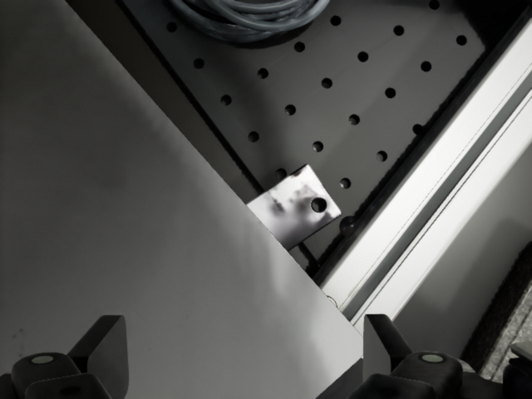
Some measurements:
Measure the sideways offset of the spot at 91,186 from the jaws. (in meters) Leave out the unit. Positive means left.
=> 0.077
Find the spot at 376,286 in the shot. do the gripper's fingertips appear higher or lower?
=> lower
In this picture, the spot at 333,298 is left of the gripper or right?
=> right
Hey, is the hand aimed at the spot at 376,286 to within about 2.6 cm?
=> no
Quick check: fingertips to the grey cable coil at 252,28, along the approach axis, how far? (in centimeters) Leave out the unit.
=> 15.3
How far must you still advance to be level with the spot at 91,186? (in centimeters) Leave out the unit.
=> 11.9
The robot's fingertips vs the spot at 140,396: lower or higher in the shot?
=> higher
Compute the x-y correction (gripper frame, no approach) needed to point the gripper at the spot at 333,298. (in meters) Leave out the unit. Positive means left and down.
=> -0.038, 0.018
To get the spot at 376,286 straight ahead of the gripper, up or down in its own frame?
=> down
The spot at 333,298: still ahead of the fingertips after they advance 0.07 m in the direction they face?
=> yes
